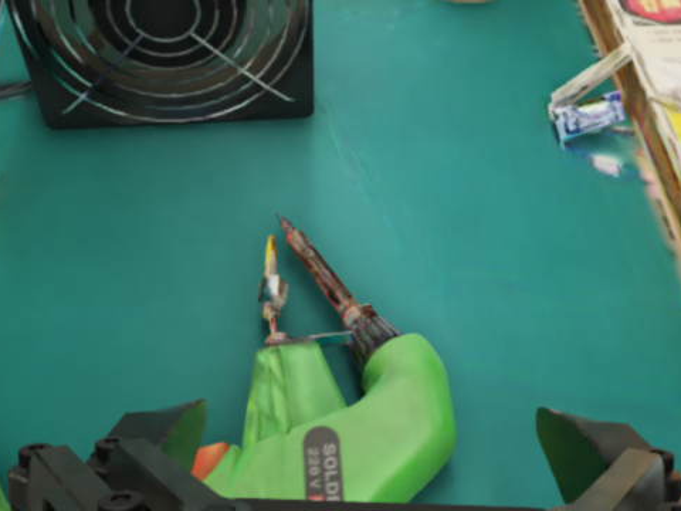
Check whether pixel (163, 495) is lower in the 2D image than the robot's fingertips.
yep

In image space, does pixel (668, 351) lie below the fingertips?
nope

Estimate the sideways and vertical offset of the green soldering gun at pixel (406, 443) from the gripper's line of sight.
right by 12 mm; down by 19 mm

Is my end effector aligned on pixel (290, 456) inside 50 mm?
yep

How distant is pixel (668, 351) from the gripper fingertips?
about 142 mm

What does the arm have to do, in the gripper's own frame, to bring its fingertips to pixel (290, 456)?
left by 24 mm; down by 23 mm; forward by 25 mm

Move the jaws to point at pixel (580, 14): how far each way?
right by 118 mm; up by 141 mm

